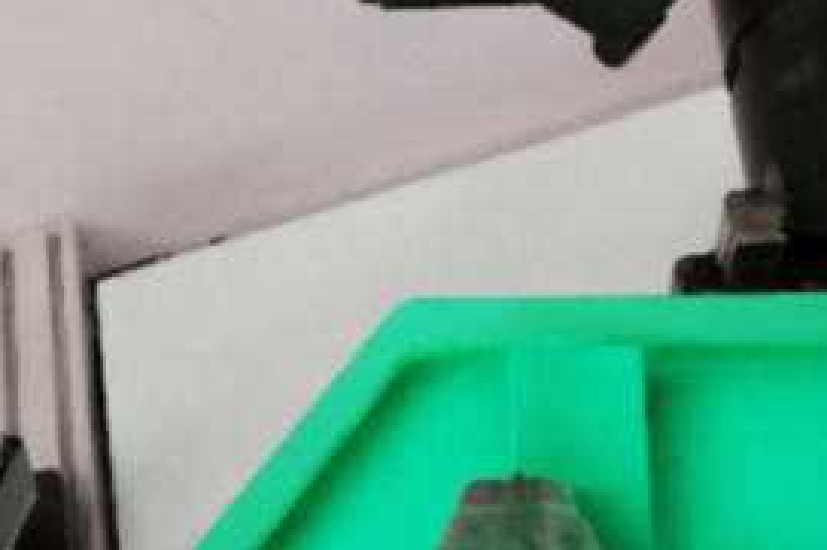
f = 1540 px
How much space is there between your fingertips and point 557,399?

0.5 inches.

